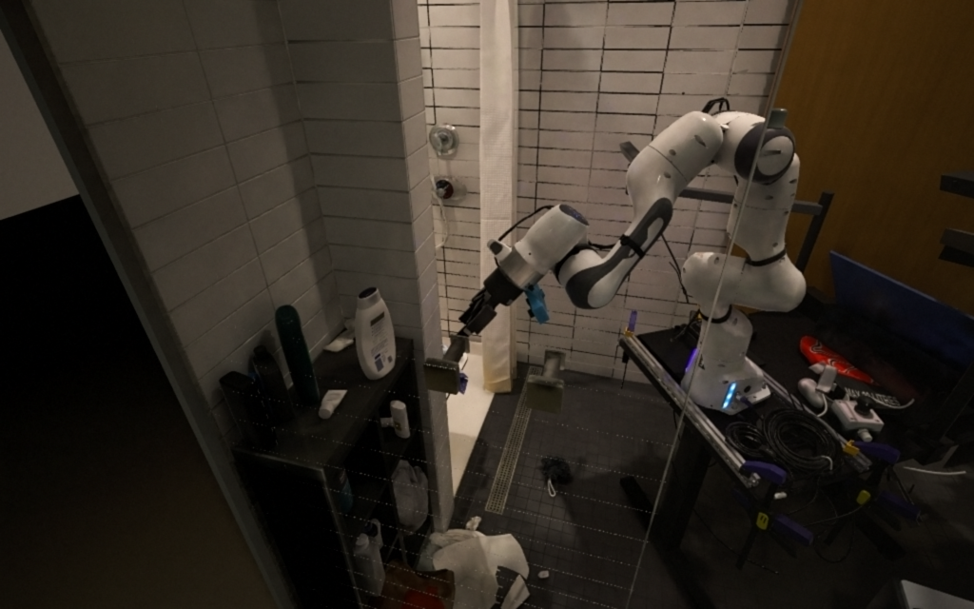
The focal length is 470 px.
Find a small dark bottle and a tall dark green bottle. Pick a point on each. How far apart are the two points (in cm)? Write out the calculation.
Small dark bottle: pixel (284, 411), depth ≈ 100.1 cm
Tall dark green bottle: pixel (286, 333), depth ≈ 94.9 cm
Offset across the image ≈ 17.0 cm
Depth offset = 100.1 − 94.9 = 5.2 cm
Total distance = √(offset across the image² + depth offset²) = √(17.0² + 5.2²) = 17.8 cm
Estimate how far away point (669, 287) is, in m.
2.179
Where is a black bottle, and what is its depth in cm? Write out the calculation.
Pixel: (235, 382)
Opposite edges: (233, 371), (264, 445)
Apparent size = √((264 − 233)² + (445 − 371)²) = 80 px
True size ≈ 15.9 cm
Depth = focal length × true size ÷ apparent size = 470 × 15.9 ÷ 80 = 93.4 cm
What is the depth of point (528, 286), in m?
0.943
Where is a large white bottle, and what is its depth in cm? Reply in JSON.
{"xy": [378, 338], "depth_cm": 110.7}
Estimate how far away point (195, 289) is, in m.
0.831
